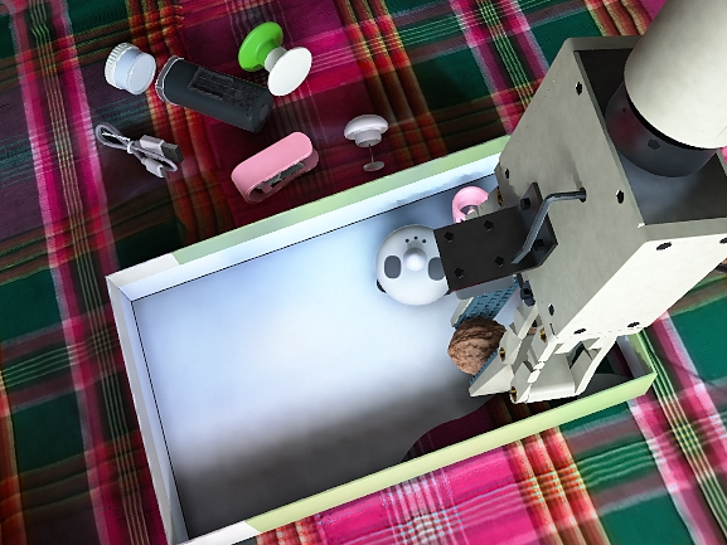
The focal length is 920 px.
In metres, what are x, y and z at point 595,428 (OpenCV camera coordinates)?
(0.119, 0.080, 0.471)

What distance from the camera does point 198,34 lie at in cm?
60.1

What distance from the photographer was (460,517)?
46.1cm

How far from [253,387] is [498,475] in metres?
0.138

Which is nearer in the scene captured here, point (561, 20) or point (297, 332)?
point (297, 332)

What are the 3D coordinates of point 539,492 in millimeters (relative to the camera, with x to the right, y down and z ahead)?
(89, 111, 461)

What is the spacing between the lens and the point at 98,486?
1.605 feet

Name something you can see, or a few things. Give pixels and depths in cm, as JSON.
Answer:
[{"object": "pink clip", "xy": [290, 154], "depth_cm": 53.3}, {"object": "dark grey flashlight", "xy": [234, 95], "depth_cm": 55.2}, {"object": "grey bundled cable", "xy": [175, 155], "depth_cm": 55.2}]

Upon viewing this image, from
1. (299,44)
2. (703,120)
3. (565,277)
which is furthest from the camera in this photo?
(299,44)

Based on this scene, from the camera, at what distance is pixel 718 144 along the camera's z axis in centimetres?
27.3

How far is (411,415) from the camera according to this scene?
1.586 ft

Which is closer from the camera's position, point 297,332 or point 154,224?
point 297,332

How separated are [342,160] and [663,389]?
0.737ft

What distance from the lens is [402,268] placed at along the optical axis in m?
0.495

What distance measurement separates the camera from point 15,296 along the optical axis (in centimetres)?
53.9

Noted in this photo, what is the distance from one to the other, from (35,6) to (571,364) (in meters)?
0.429

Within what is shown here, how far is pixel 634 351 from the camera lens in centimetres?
46.2

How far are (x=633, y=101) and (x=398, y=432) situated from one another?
0.831 feet
